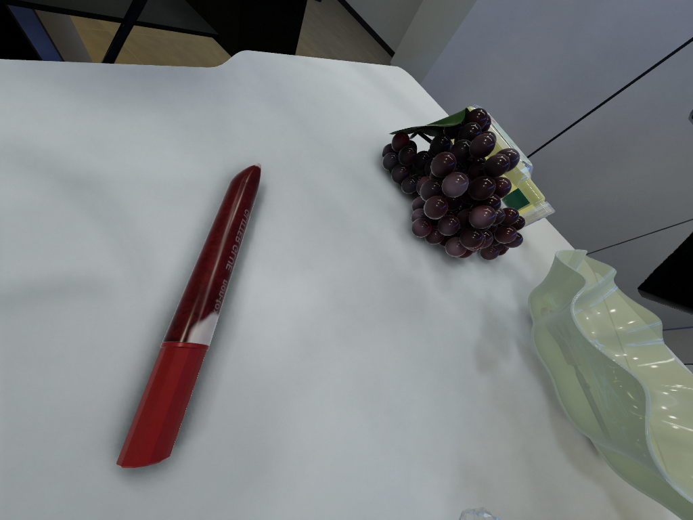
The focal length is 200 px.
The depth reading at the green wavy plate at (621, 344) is 23.3 centimetres.
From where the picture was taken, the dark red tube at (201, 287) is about 7.9 centimetres away.
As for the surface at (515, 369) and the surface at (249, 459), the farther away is the surface at (515, 369).
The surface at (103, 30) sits 100.6 centimetres from the camera.
